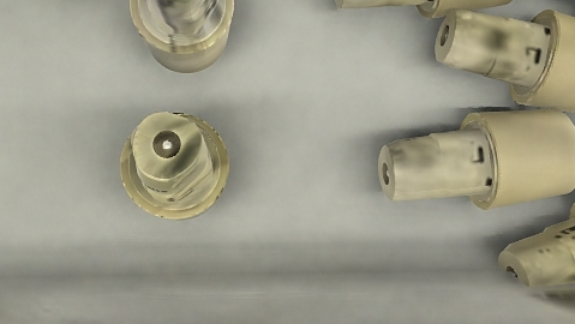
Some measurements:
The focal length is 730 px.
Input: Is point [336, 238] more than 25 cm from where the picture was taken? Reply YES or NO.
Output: NO.
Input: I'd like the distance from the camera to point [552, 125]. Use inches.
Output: About 6.2 in.
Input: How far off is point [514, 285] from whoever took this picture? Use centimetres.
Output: About 15.6 cm.
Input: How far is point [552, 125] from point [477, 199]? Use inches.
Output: About 0.9 in.
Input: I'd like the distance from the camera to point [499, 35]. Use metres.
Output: About 0.162 m.
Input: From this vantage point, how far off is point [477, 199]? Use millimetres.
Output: About 167 mm.
